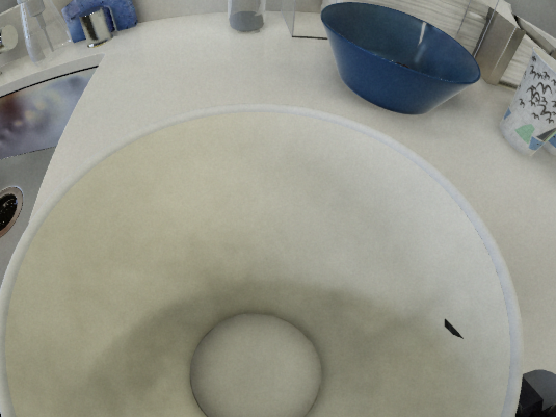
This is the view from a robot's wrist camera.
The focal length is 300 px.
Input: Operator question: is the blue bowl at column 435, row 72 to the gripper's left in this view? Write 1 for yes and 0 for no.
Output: 0
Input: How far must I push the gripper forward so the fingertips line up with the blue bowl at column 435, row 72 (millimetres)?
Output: roughly 250 mm
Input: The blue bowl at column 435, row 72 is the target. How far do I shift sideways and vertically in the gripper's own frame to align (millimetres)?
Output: 212 mm to the right and 147 mm up
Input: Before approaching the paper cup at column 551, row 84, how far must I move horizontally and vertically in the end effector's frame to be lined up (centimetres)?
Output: 29.6 cm to the right and 13.8 cm up
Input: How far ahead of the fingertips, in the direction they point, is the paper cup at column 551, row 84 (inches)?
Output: roughly 5.3 in
